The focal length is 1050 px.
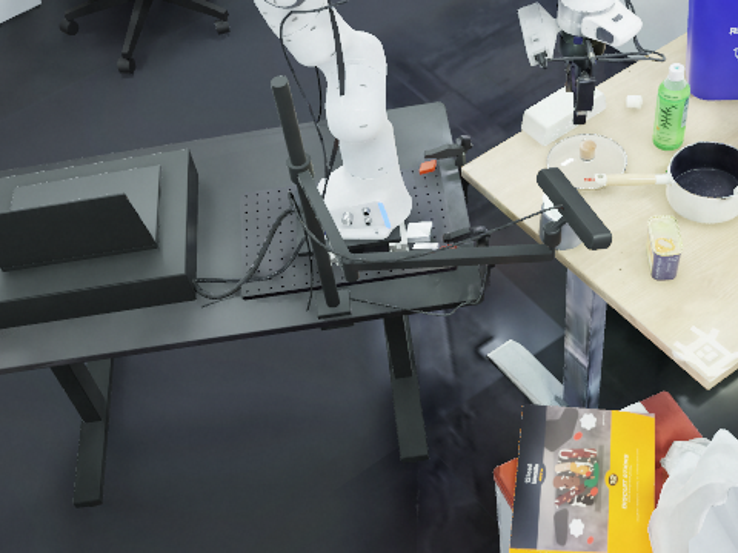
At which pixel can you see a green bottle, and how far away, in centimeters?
(674,123), 221.4 centimeters

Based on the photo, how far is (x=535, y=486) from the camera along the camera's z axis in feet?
6.482

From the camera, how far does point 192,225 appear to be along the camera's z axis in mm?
2297

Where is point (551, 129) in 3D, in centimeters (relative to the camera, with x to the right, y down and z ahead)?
(40.0, -32.2, 230.8)

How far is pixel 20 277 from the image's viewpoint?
7.211 feet

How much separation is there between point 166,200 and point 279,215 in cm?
26.3

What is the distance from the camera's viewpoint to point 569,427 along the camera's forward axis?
204.1 centimetres

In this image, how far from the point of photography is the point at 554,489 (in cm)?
196.7

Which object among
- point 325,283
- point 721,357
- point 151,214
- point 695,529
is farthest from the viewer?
point 151,214

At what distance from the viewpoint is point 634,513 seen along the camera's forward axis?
191.6 centimetres

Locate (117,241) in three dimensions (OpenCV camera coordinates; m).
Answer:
(-0.520, -0.072, 2.155)

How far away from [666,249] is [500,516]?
65.2 centimetres

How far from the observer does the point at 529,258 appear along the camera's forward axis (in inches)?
64.07

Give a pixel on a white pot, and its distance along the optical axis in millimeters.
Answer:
(695, 168), 2230 millimeters

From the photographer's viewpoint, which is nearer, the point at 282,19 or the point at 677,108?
the point at 282,19

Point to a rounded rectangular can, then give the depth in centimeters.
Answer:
(668, 255), 200.2 centimeters

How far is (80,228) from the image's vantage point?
82.07 inches

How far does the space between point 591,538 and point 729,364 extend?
405 mm

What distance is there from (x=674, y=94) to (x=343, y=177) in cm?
69.9

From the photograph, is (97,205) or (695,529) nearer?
(695,529)
